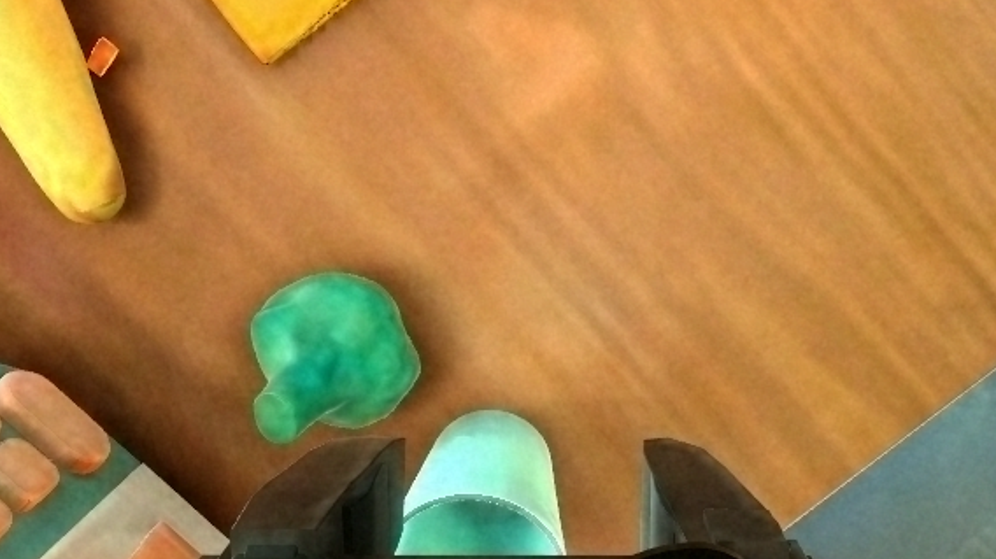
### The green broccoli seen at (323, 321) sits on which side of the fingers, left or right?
Left

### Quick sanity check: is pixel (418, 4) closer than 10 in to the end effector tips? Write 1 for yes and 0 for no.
1

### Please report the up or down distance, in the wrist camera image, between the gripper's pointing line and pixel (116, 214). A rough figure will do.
2 in up

